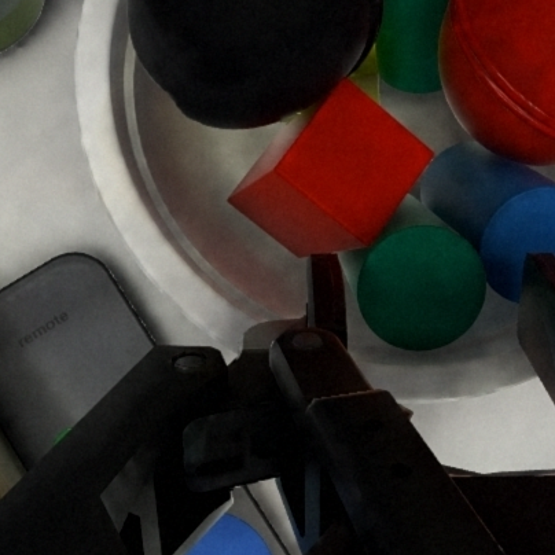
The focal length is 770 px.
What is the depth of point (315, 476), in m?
0.101
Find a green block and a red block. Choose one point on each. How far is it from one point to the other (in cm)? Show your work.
Green block: pixel (418, 272), depth ≈ 17.3 cm
Red block: pixel (350, 183), depth ≈ 17.5 cm
Difference across the image ≈ 2.5 cm
Depth difference = 17.5 - 17.3 = 0.2 cm
Straight-line distance = √(difference across the image² + depth difference²) = √(2.5² + 0.2²) = 2.5 cm
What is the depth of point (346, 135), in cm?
17.5
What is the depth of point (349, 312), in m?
0.219
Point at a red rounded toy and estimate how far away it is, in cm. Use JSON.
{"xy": [552, 15], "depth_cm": 16.8}
